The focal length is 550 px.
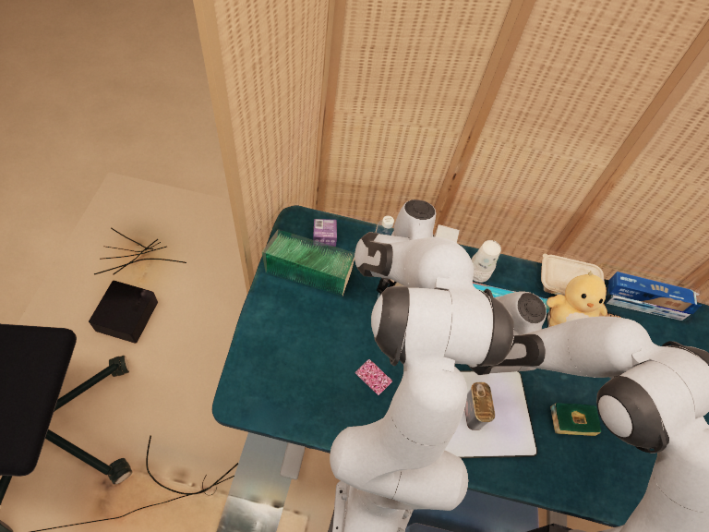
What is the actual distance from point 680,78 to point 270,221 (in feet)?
4.05

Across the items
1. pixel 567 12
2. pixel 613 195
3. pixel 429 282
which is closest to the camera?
pixel 429 282

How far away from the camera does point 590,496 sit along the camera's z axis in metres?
1.35

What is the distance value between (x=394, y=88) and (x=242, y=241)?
0.66 meters

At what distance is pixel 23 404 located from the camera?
159.8cm

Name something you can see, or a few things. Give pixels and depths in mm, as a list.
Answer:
- blue cookie box (677,301): 1577 mm
- office chair (20,385): 1625 mm
- long blue box (613,299): 1625 mm
- black case (134,302): 2217 mm

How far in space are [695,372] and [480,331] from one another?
0.36 m

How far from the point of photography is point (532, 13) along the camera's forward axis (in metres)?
1.45

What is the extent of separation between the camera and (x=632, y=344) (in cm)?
89.8

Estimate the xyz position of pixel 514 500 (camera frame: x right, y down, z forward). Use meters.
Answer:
(0.392, 0.572, 1.334)

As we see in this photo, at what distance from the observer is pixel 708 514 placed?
2.734ft

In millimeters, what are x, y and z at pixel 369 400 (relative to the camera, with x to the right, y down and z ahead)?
(40, 349, 1418)

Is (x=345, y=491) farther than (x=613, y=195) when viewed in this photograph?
No

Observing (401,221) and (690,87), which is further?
(690,87)

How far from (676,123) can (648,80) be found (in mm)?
173

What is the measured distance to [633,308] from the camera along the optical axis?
164.4 centimetres

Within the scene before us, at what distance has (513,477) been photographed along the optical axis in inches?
53.20

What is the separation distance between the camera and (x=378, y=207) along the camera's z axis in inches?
85.05
